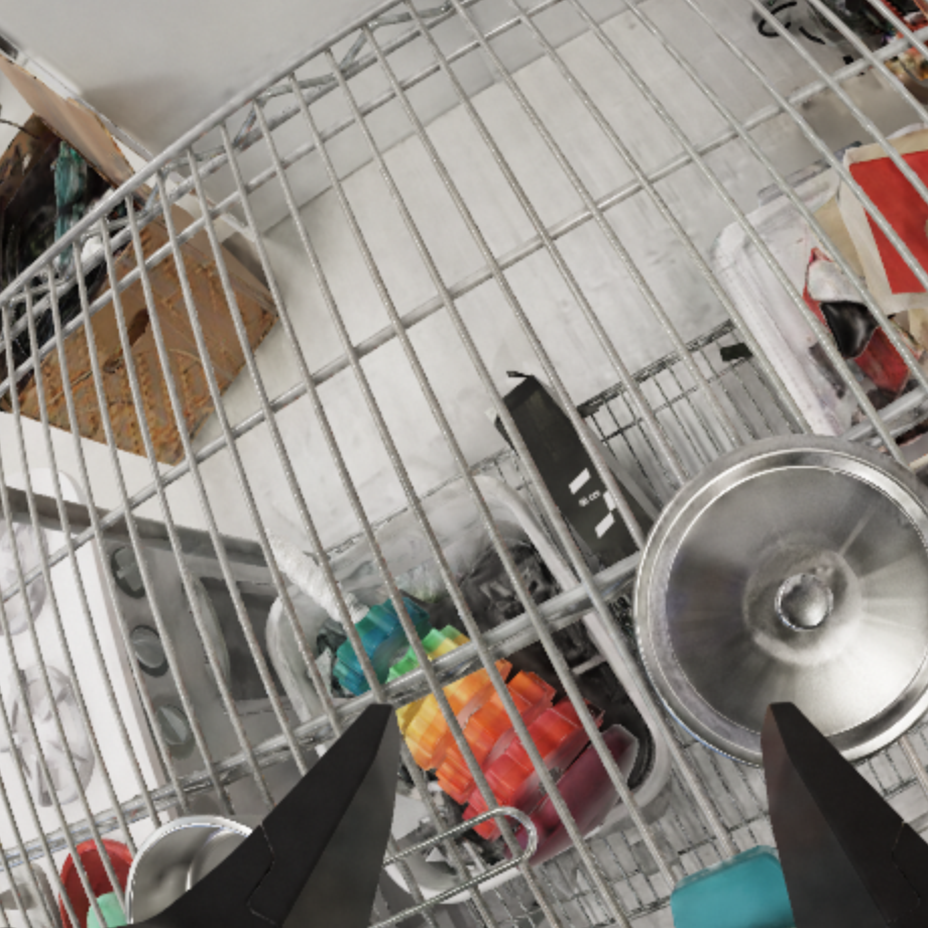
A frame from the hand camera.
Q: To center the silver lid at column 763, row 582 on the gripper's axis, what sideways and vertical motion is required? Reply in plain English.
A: To line the gripper up with the silver lid at column 763, row 582 in its own frame, it should move 5.3 centimetres to the right and 3.4 centimetres down.
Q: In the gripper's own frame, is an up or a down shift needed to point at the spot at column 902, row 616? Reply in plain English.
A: To aim directly at the spot at column 902, row 616, the end effector must shift, in its own frame, down.
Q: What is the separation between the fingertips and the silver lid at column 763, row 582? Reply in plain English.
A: The silver lid at column 763, row 582 lies roughly 10.5 centimetres from the fingertips.
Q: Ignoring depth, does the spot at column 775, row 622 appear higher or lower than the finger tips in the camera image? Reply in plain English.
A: In the camera image, the spot at column 775, row 622 appears higher than the finger tips.
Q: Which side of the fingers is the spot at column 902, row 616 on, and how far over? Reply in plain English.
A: I need to move sideways to line up with the spot at column 902, row 616, and the move is 9.3 centimetres to the right.
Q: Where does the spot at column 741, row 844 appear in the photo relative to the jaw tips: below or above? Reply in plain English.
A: The spot at column 741, row 844 appears below the jaw tips in the photo.
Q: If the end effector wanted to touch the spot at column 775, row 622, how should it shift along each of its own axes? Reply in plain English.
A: Measured from the fingertips in the tool frame, the spot at column 775, row 622 lies 5.6 centimetres to the right, 4.2 centimetres down and 7.6 centimetres forward.
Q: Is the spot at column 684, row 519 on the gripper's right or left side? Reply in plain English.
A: Relative to the gripper, the spot at column 684, row 519 is on the right.
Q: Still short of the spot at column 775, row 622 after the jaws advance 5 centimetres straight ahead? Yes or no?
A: yes
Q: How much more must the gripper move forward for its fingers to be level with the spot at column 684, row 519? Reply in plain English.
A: Measured along the approach axis, the fingertips are short of the spot at column 684, row 519 by 10.2 centimetres.
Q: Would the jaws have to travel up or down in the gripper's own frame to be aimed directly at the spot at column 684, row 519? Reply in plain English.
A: In the gripper's frame, pointing straight at the spot at column 684, row 519 requires the gripper to move down.
